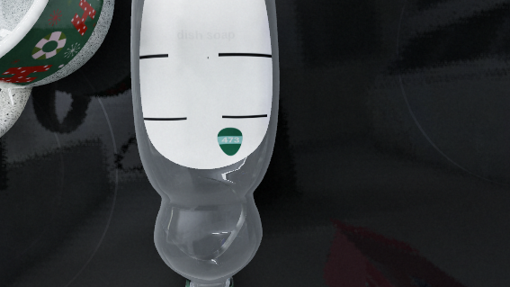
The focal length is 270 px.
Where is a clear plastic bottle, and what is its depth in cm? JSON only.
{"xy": [181, 53], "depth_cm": 14.0}
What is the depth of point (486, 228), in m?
0.20
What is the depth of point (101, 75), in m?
0.19
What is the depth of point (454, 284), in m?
0.20
